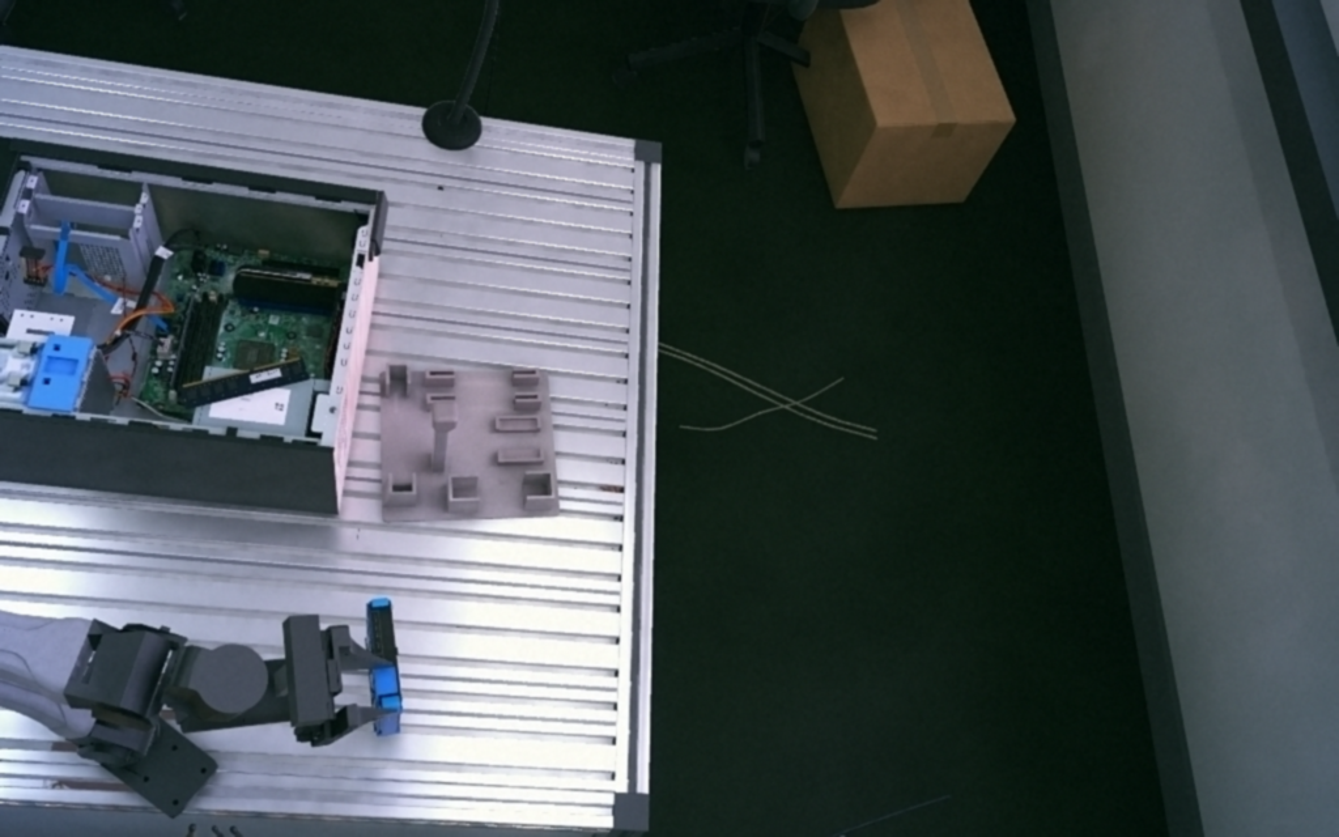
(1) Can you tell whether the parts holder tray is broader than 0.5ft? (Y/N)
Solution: Y
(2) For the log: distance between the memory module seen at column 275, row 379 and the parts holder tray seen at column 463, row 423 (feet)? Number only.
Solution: 0.9
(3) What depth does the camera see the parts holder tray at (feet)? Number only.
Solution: 5.1
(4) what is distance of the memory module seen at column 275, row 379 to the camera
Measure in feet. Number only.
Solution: 4.4
